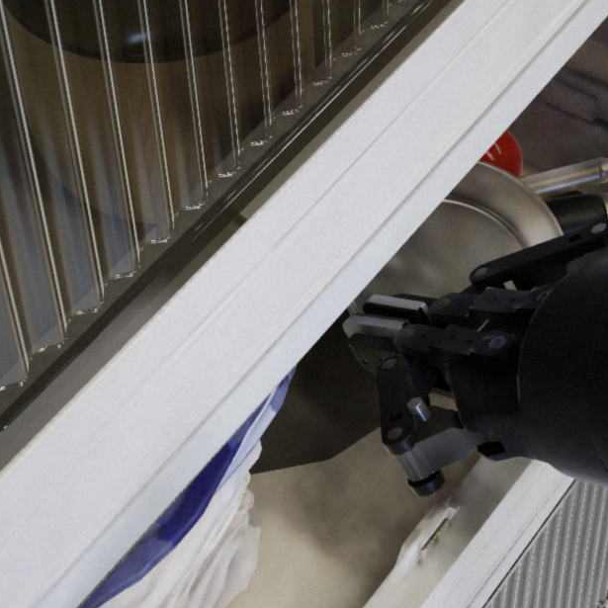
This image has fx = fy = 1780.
Q1. I want to know how far the surface at (360, 115) is from the camera. Round it.
A1. 16 inches

Q2. does the camera sit more than 9 inches from the surface at (69, 427)
A2. Yep

Q3. Can you tell if the surface at (185, 462) is more than 40 inches away from the camera?
A3. Nope

Q4. What's the length of the vector from the surface at (360, 115) to the surface at (413, 422)? Round it.
A4. 8 inches

Q5. Which one is more distant from the lens: the surface at (413, 422) or the surface at (350, 509)?
A5. The surface at (350, 509)

Q6. Could you estimate how far the surface at (384, 326) is from the camera? Round it.
A6. 26 inches

Q7. depth of the surface at (477, 520)
Round it.
A7. 26 inches

